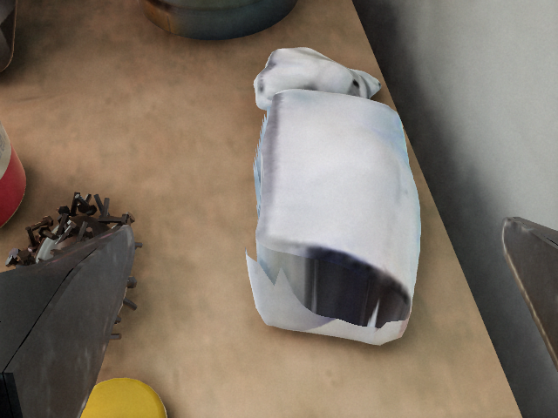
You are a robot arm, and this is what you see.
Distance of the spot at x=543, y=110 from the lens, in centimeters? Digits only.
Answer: 23.0
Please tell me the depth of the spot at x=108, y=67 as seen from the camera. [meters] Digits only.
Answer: 0.343
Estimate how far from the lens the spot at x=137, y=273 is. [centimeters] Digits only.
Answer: 26.4
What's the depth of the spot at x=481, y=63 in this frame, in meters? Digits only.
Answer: 0.275
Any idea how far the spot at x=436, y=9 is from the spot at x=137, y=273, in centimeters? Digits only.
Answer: 18.7
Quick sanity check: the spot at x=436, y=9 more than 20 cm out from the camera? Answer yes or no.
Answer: yes
